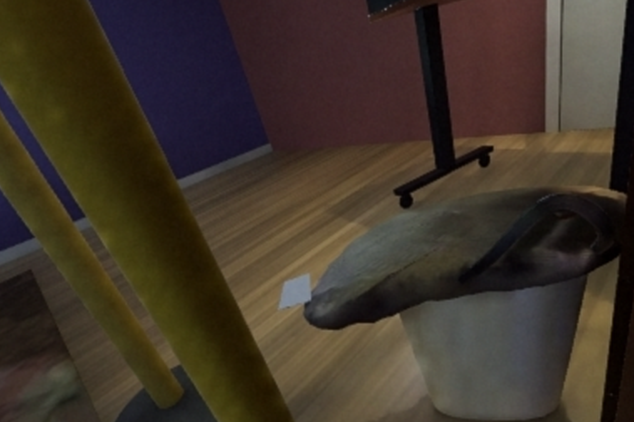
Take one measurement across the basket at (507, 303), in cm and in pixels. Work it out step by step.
True span ≈ 47.6 cm
Edges: (279, 303), (582, 303)
Span in pixels = 582 - 279 = 303 px
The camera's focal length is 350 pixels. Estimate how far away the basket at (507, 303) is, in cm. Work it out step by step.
Distance = focal length * true span / span in pixels = 350 * 47.6 / 303 = 55.0 cm
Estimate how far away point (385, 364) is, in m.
0.909
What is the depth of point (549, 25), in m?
1.927
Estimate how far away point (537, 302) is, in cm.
53.9
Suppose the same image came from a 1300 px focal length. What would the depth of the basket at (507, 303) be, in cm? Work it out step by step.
Distance = focal length * true span / span in pixels = 1300 * 47.6 / 303 = 204.2 cm
